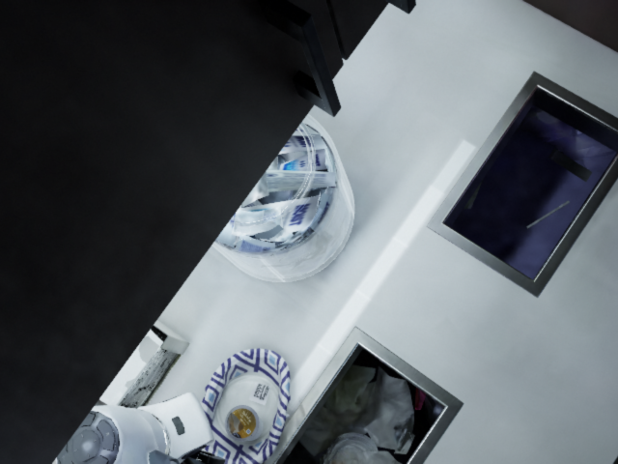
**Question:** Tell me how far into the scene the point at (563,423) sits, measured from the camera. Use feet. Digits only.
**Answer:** 4.0

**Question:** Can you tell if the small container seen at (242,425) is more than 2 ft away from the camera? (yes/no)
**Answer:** Yes.

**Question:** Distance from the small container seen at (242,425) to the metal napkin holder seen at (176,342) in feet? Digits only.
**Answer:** 0.5

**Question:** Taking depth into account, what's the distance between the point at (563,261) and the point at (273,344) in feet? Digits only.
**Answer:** 1.4

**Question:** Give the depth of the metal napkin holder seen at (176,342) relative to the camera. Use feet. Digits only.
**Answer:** 4.1

